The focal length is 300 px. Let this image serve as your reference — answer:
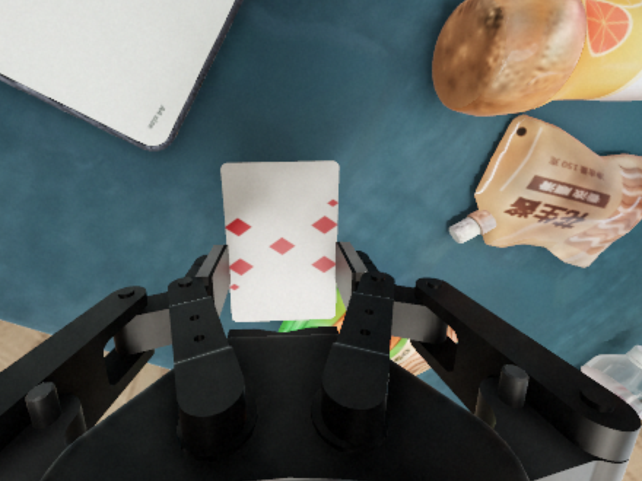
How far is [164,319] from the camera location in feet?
0.328

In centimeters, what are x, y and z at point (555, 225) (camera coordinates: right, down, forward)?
(19.6, -1.8, 28.1)

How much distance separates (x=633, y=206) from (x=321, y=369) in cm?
33.2

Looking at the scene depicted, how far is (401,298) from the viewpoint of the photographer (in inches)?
4.44

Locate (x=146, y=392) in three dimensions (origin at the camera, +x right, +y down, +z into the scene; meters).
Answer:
(-0.038, 0.032, 0.064)

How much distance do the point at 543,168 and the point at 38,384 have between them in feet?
1.036

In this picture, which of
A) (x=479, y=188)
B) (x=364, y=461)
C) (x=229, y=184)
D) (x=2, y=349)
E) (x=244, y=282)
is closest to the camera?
(x=364, y=461)

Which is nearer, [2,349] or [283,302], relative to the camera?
[283,302]

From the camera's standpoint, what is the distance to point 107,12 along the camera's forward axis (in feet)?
0.427

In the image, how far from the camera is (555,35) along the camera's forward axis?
14.3cm

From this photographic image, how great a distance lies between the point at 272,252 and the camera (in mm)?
151

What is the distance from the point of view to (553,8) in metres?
0.141

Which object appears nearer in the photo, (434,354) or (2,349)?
(434,354)

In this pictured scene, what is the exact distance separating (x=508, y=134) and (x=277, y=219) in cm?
20.1

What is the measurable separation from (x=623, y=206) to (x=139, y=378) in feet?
2.360

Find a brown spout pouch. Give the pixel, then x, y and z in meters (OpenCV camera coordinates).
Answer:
[597,204], at (0.222, -0.034, 0.270)

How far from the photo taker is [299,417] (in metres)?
0.062

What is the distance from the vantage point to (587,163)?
0.260 m
